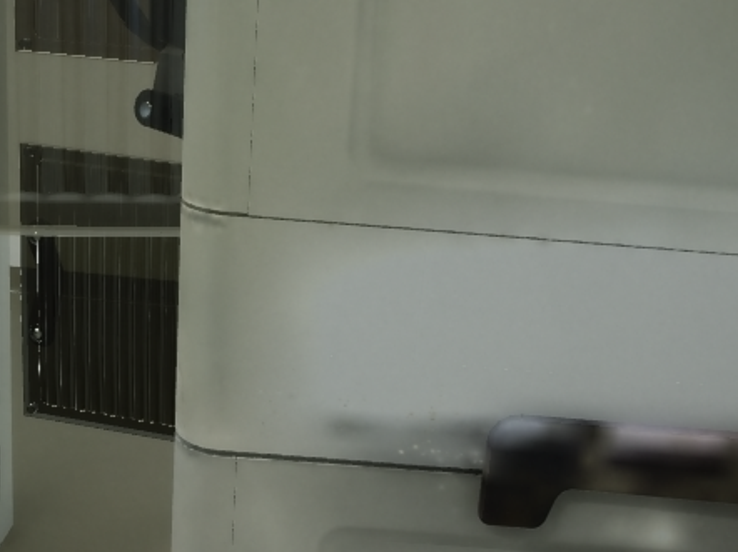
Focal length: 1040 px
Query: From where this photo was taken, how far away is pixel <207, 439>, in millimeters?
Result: 267 millimeters
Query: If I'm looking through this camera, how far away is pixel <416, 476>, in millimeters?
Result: 271 millimeters
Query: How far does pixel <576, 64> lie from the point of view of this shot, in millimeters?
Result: 243 millimeters
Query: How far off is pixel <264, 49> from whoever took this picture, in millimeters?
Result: 238 millimeters
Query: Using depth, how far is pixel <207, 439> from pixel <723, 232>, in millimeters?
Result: 138 millimeters
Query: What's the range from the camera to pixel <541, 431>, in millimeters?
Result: 264 millimeters
